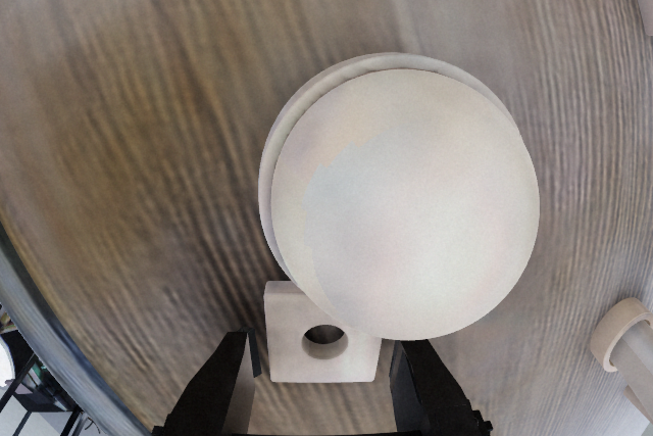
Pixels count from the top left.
Input: sideways offset the spot at pixel (490, 393) vs gripper
A: right by 0.09 m
B: left by 0.09 m
Output: A
Input: sideways offset the spot at pixel (164, 233) vs gripper
A: left by 0.06 m
B: right by 0.06 m
Output: A
Input: how far the spot at pixel (413, 18) from gripper fingers
A: 0.19 m
B: 0.12 m
C: 0.32 m
Output: B
Input: In the wrist camera image, does the gripper need to move up or down to point straight at the spot at pixel (164, 233)?
A: up
B: down
Output: A
